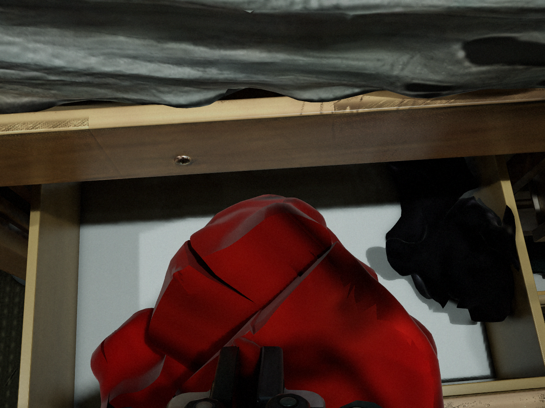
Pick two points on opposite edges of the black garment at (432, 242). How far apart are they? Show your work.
Actual size ≈ 15.4 cm
Edges: (385, 245), (515, 237)
Size in pixels = sqrt((515 - 385)^2 + (245 - 237)^2) = 130 px
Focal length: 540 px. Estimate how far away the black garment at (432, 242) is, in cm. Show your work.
Depth = focal length * actual size / size in pixels = 540 * 15.4 / 130 = 64.0 cm
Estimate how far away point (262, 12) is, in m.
0.301
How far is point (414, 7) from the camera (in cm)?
30.0
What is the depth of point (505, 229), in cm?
64.7
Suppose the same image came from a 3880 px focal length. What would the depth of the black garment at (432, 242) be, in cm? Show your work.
Depth = focal length * actual size / size in pixels = 3880 * 15.4 / 130 = 459.6 cm
